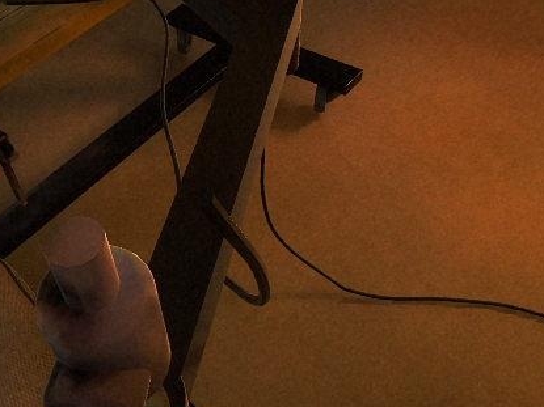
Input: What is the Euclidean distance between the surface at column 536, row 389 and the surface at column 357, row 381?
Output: 1.0 ft
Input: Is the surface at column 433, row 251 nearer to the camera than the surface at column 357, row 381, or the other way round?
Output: The surface at column 357, row 381
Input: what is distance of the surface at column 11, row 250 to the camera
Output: 3.7 ft
